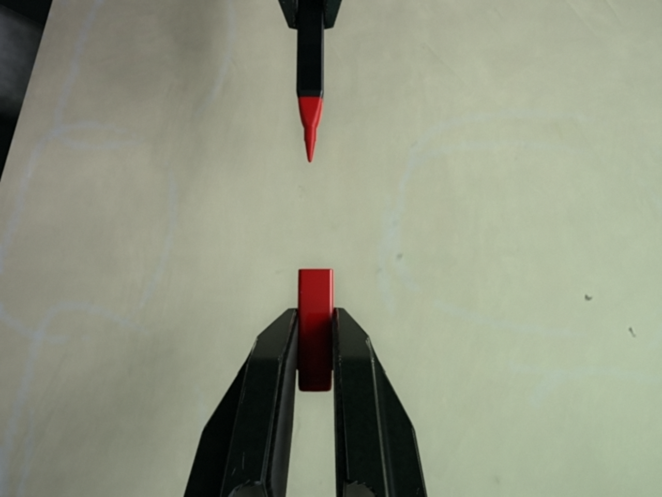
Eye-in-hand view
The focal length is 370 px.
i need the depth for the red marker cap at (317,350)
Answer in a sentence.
The range from the camera to the red marker cap at (317,350) is 0.105 meters.

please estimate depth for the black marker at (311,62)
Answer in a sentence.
The black marker at (311,62) lies at roughly 0.128 meters from the camera.

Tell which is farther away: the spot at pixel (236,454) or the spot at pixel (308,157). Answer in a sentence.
Out of the spot at pixel (236,454) and the spot at pixel (308,157), the one further from the camera is the spot at pixel (308,157).

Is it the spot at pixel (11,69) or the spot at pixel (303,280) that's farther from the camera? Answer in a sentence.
Between the spot at pixel (11,69) and the spot at pixel (303,280), the object deeper in the scene is the spot at pixel (11,69).

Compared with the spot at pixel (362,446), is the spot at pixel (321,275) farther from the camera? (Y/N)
Y

